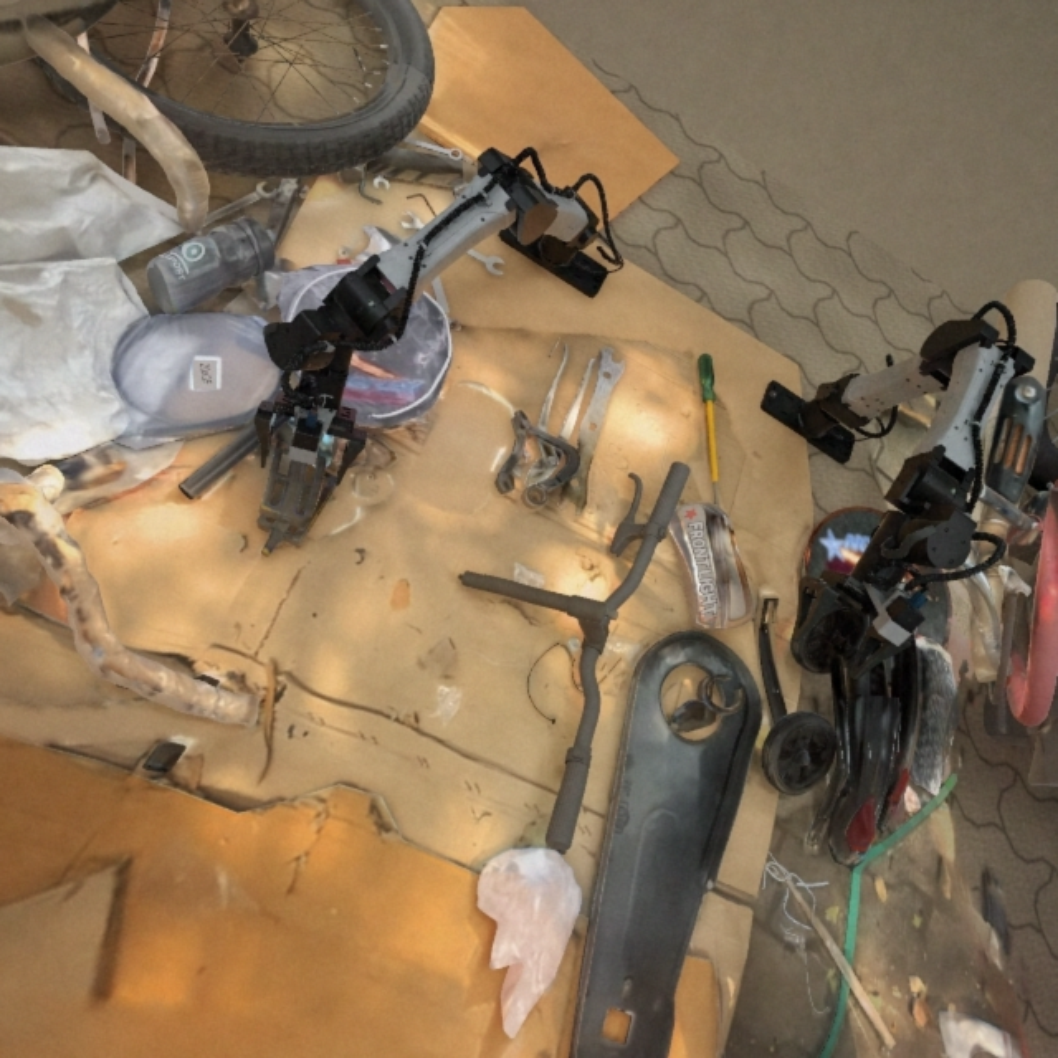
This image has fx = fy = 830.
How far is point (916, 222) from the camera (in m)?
1.87
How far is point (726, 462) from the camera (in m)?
1.44
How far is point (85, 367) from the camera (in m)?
1.06
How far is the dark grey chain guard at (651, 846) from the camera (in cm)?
118.0
